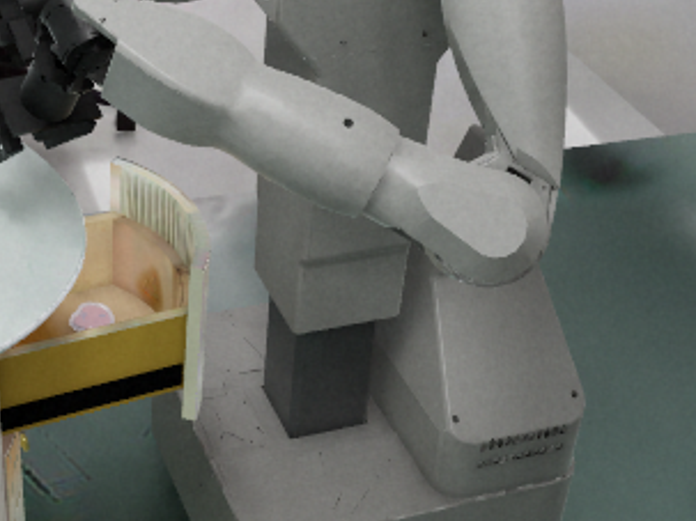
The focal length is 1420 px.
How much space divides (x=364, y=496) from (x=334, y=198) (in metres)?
0.70

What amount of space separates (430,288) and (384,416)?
0.23 m

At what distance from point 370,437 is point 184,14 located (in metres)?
0.88

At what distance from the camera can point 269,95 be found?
51.87 inches

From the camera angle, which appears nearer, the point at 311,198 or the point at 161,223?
the point at 311,198

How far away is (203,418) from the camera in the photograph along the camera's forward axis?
6.650 feet

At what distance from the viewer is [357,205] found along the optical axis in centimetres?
134.2

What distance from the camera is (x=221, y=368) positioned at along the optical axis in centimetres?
212.2

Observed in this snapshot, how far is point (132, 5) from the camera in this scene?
1.31m

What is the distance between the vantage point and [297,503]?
190.5 centimetres

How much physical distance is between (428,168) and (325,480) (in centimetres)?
73.7

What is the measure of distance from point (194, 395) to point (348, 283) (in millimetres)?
291

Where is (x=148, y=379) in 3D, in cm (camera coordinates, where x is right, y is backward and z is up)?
(-23.2, -163.2, -13.9)

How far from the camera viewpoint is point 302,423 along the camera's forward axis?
200.3 centimetres

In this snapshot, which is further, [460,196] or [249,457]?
[249,457]

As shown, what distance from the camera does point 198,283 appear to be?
1578mm

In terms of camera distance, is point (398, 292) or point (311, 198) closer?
point (311, 198)

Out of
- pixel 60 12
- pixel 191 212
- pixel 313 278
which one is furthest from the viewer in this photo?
pixel 313 278

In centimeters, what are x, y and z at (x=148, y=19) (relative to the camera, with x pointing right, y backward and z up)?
(-18.6, -131.2, 22.6)

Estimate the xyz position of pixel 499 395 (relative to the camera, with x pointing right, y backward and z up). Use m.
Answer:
(0.203, -1.924, -0.182)

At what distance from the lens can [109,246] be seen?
177.7cm

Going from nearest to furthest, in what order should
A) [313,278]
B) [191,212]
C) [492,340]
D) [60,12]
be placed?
[60,12]
[191,212]
[313,278]
[492,340]

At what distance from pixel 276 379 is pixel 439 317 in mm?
258
